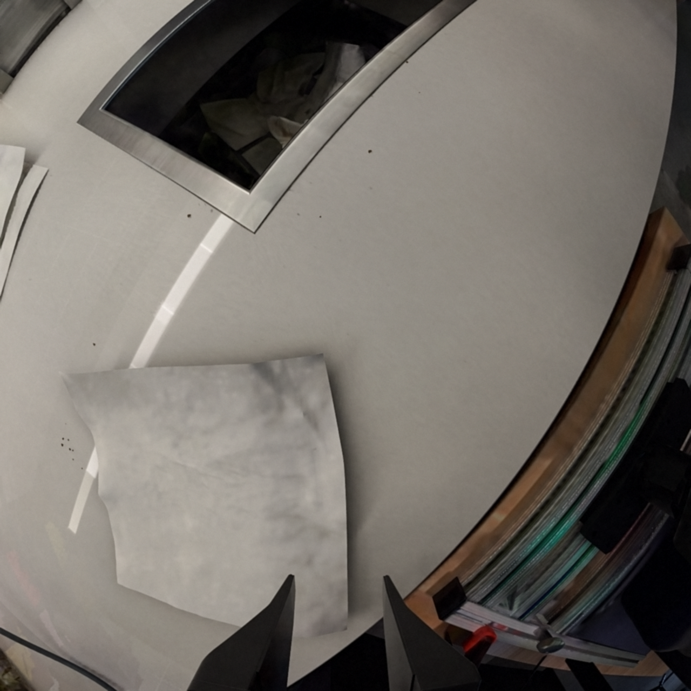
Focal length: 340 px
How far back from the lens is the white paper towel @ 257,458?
157 millimetres, roughly.

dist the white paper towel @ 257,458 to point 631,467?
345 millimetres or so.

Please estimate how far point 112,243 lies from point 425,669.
It comes to 256 millimetres.

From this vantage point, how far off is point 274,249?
171 millimetres.

